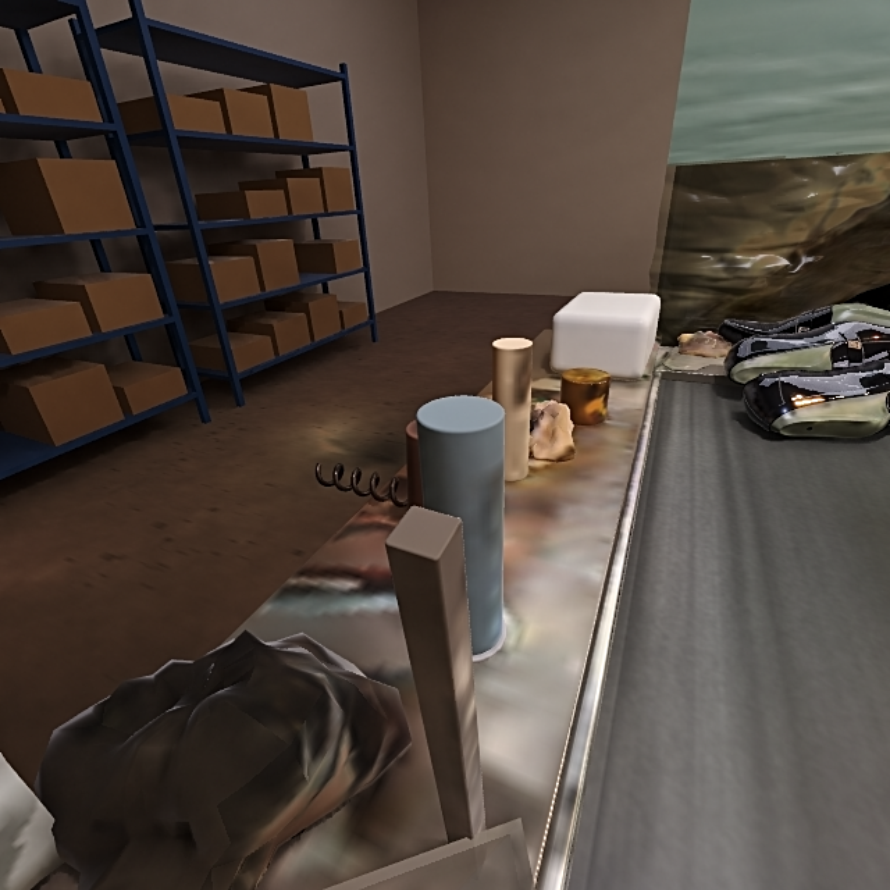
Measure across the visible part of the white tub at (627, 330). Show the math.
True size ≈ 17.6 cm
Edges: (552, 328), (654, 339)
Size in the image = √((654 − 552)² + (339 − 328)²) = 103 px
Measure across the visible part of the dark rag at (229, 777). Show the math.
True size ≈ 10.9 cm
Edges: (183, 660), (266, 870)
Size in the image = √((266 − 183)² + (870 − 660)²) = 226 px
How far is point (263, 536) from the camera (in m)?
1.65
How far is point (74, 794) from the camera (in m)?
0.22
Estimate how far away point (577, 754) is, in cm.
26.7
